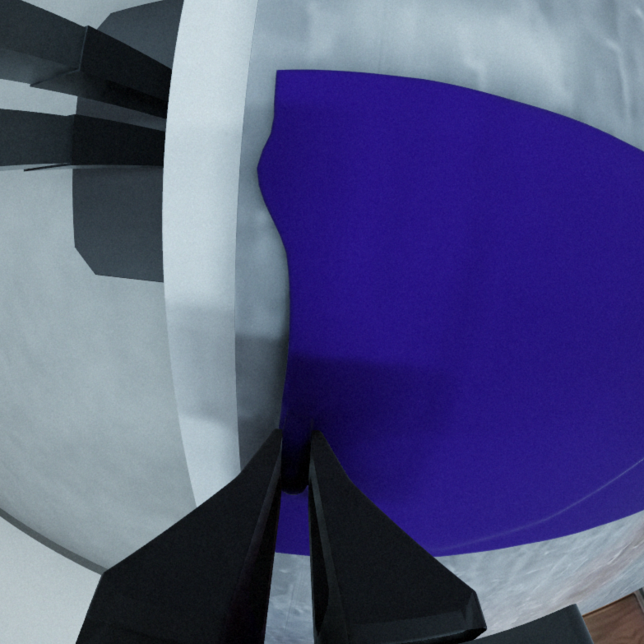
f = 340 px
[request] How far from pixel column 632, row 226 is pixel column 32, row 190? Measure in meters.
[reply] About 1.392 m.
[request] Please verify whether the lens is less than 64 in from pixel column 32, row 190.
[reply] Yes.
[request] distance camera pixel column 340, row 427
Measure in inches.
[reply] 4.3 in from the camera.
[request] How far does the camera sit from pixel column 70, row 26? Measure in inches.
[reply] 6.4 in or so.
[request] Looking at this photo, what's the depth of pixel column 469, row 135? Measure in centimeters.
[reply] It's about 8.0 cm away.
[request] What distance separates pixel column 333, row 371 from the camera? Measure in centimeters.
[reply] About 10.5 cm.
